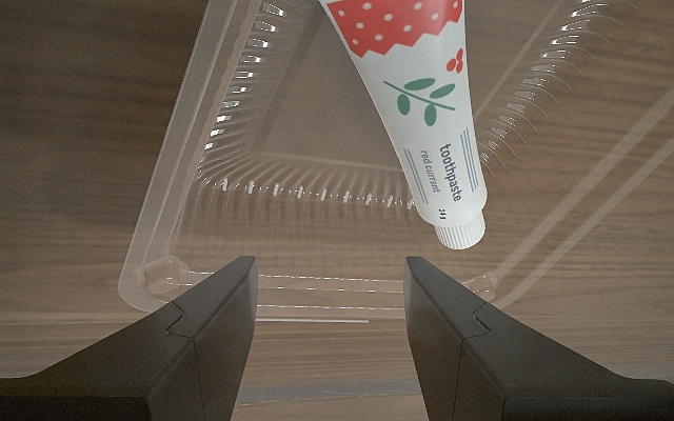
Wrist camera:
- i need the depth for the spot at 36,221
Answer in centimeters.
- 22.5 cm
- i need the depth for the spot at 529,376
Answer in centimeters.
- 10.6 cm
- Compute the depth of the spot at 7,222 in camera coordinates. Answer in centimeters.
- 22.2 cm
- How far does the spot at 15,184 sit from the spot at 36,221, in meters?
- 0.019 m
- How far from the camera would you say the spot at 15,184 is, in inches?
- 8.3 in
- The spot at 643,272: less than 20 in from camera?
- yes
